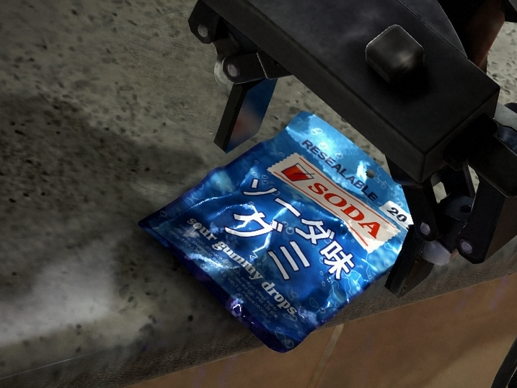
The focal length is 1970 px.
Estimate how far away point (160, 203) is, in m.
0.797
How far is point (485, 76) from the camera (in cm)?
60.5
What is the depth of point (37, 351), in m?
0.731
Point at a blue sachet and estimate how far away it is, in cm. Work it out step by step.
Pixel: (280, 250)
Opposite edges: (233, 160), (348, 302)
Span in the image = √((348 − 233)² + (302 − 160)²) = 183 px
True span ≈ 7.8 cm
Depth = focal length × true span ÷ span in the image = 1970 × 7.8 ÷ 183 = 84.0 cm
